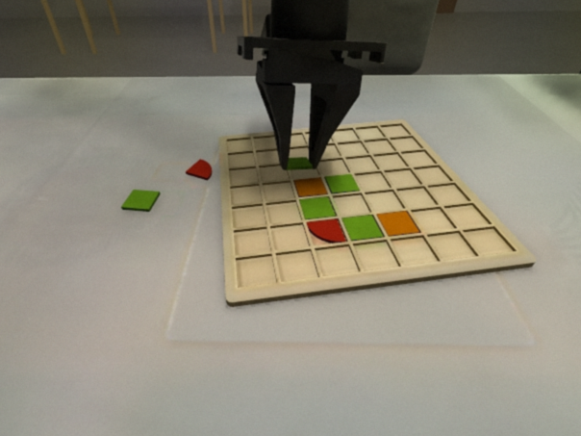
- extra depth of the point at (472, 223) over the point at (315, 7): 6 centimetres
- extra depth of the wooden grid board at (441, 209) over the point at (277, 35): 5 centimetres
- extra depth of the point at (416, 5) over the point at (397, 166): 15 centimetres
